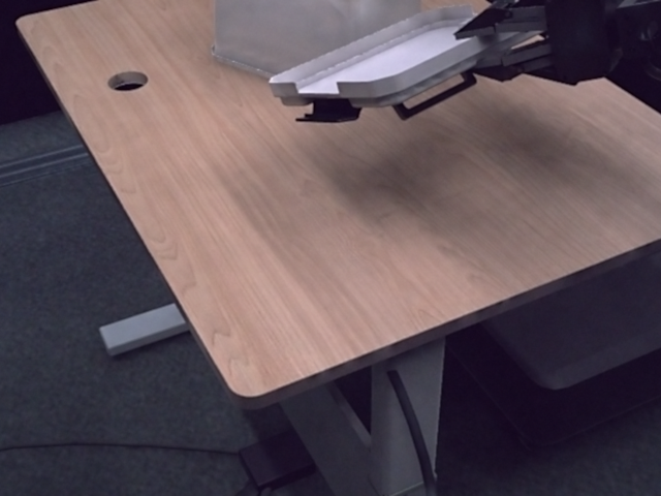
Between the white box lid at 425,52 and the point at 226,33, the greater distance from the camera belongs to the point at 226,33.
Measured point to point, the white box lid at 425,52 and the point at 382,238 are 0.6 ft apart.
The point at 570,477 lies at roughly 4.7 ft from the camera.
